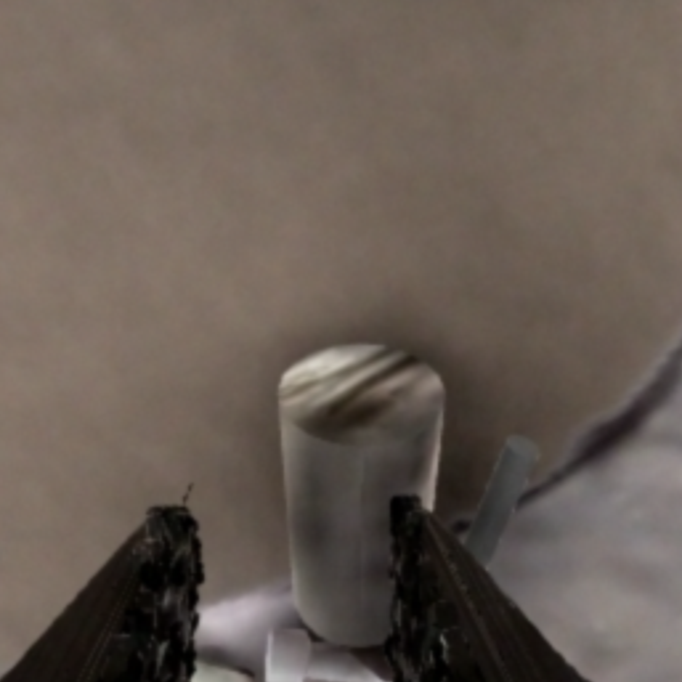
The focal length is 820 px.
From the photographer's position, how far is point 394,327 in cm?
10.6

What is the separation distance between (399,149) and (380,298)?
0.020 metres

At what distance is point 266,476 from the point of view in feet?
0.389

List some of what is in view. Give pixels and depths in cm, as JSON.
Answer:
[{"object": "solenoid plunger", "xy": [359, 412], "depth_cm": 9.5}]

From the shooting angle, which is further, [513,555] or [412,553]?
[513,555]

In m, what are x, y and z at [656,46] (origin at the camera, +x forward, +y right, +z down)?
(0.089, 0.035, -0.033)

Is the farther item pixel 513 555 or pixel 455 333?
pixel 513 555

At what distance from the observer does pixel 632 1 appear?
8.6 cm

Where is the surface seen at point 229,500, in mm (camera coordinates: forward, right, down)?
(120, -16, 22)

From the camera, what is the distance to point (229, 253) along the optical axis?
10.0cm

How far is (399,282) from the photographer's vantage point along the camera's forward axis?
0.103 m

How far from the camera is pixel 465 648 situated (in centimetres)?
6.7

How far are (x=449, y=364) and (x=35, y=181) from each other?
0.186ft

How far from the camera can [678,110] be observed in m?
0.093

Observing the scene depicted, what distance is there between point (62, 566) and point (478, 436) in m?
0.064

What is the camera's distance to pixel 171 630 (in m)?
0.085

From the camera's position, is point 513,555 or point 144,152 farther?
point 513,555

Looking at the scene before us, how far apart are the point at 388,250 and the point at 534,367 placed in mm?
27
